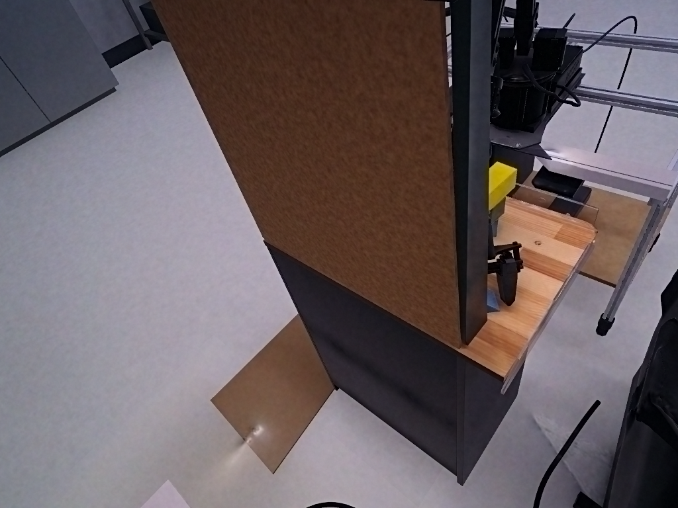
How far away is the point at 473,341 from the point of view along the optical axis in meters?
0.47

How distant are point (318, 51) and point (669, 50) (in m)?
0.84

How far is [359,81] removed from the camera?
0.990 feet

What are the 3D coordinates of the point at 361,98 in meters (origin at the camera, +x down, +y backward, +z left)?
(-0.113, -0.311, -0.016)

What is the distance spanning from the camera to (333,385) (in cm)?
102.7

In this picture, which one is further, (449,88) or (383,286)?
(449,88)

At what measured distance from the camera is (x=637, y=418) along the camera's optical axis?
1.362ft

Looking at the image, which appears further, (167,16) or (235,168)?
(235,168)

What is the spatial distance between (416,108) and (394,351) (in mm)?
400

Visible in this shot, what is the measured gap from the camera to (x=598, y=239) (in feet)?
3.21

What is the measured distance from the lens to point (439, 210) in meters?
0.34

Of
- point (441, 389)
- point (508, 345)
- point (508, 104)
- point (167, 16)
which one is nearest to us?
point (167, 16)

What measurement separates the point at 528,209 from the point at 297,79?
39.0 cm

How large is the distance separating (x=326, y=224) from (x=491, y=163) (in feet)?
1.91

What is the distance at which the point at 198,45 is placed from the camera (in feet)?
1.35

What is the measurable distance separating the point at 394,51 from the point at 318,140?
0.13m

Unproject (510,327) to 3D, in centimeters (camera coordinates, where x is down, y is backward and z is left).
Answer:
(8.2, -47.8, -19.1)

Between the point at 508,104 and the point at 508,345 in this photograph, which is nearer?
the point at 508,345

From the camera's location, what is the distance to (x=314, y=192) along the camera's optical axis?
1.481 feet

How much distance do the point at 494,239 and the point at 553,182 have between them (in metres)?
0.18

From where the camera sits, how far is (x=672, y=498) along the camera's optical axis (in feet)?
1.30

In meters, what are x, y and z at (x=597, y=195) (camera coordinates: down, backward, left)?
(-0.146, -1.068, -0.644)

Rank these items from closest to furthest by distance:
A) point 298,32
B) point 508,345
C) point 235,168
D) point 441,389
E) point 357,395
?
1. point 298,32
2. point 508,345
3. point 235,168
4. point 441,389
5. point 357,395
